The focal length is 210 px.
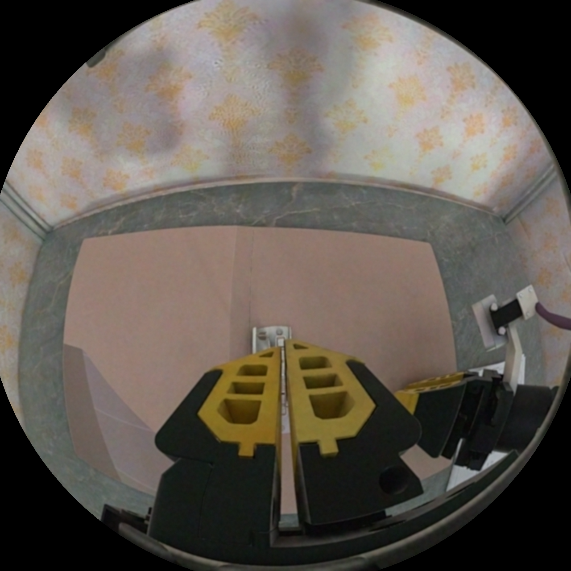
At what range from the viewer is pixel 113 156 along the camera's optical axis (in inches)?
7.28

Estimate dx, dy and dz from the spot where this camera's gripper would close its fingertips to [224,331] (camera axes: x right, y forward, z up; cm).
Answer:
(-5.2, 8.0, -1.1)

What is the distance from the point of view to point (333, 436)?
31mm

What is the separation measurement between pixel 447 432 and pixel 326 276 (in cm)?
17.5

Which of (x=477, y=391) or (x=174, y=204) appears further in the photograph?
(x=174, y=204)

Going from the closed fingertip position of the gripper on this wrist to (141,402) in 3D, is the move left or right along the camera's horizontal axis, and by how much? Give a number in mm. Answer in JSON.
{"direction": "left", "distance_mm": 137}

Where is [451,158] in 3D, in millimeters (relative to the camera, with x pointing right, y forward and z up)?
(288, 227, 220)

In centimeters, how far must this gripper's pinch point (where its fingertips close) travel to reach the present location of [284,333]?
8.5

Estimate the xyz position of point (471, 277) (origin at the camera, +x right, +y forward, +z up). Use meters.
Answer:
(0.286, 0.226, 0.013)

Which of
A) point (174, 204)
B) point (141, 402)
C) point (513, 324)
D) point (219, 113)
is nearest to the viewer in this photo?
point (513, 324)

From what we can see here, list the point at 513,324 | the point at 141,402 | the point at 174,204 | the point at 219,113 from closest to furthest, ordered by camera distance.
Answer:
the point at 513,324
the point at 141,402
the point at 219,113
the point at 174,204

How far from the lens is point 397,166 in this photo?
26.6 centimetres

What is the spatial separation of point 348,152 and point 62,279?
1.605ft

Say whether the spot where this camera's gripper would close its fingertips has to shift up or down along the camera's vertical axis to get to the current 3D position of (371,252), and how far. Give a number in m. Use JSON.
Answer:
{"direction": "up", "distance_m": 0.067}

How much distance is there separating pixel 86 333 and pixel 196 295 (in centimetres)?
15.5

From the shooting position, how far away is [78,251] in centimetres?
20.9

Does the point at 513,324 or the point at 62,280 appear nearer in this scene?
the point at 513,324

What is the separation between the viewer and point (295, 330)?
18.2 cm

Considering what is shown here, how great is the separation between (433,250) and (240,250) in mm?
257

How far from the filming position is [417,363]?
178 mm

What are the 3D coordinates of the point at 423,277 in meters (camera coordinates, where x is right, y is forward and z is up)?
(0.169, 0.215, 0.010)

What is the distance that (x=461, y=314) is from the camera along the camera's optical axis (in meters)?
0.204

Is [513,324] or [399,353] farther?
[399,353]

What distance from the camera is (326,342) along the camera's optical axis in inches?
7.10

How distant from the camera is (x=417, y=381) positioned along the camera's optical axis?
170 millimetres

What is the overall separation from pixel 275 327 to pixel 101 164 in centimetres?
35.3

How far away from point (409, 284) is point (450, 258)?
0.361ft
